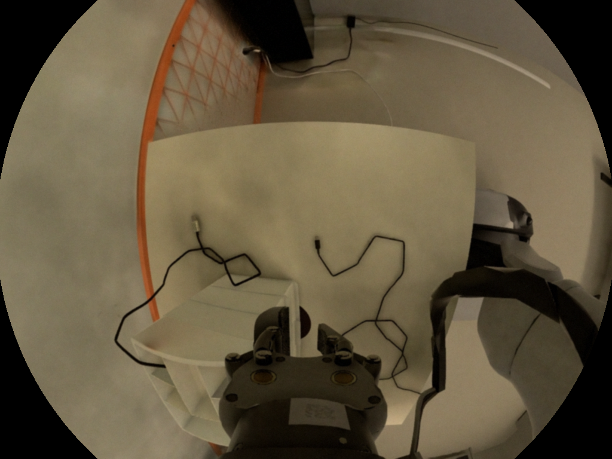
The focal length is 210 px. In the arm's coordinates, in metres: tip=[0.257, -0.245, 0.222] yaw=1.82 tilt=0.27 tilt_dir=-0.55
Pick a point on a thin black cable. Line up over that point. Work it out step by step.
Thin black cable: at (317, 244)
Spot straight below the gripper: (327, 262)
Offset right in the image: about -0.018 m
Offset up in the image: about 0.035 m
Image right, in the arm's axes = (cos(yaw), sin(yaw)) = (cos(1.82), sin(1.82)) = (-0.247, 0.969)
Image up, in the arm's axes = (-sin(yaw), cos(yaw)) = (-0.969, -0.247)
Move = offset right * image right + offset up * image up = -0.018 * (-0.247, 0.969) + 0.035 * (-0.969, -0.247) = (-0.029, -0.026) m
Goal = tip + move = (0.257, -0.245) + (-0.029, -0.026) = (0.228, -0.271) m
Length of the move = sqrt((-0.029)^2 + (-0.026)^2) = 0.039 m
Lined up to begin with (within 0.02 m)? 0.039 >= 0.02, so no
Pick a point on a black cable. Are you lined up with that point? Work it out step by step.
Black cable: at (196, 227)
Spot straight below the gripper: (327, 262)
Offset right in the image: about -0.282 m
Offset up in the image: about 0.059 m
Image right, in the arm's axes = (cos(yaw), sin(yaw)) = (cos(1.82), sin(1.82)) = (-0.247, 0.969)
Image up, in the arm's axes = (-sin(yaw), cos(yaw)) = (-0.969, -0.247)
Move = offset right * image right + offset up * image up = -0.282 * (-0.247, 0.969) + 0.059 * (-0.969, -0.247) = (0.012, -0.288) m
Goal = tip + move = (0.257, -0.245) + (0.012, -0.288) = (0.269, -0.533) m
Length of the move = sqrt(0.012^2 + (-0.288)^2) = 0.288 m
Lined up (within 0.02 m)? 0.288 >= 0.02, so no
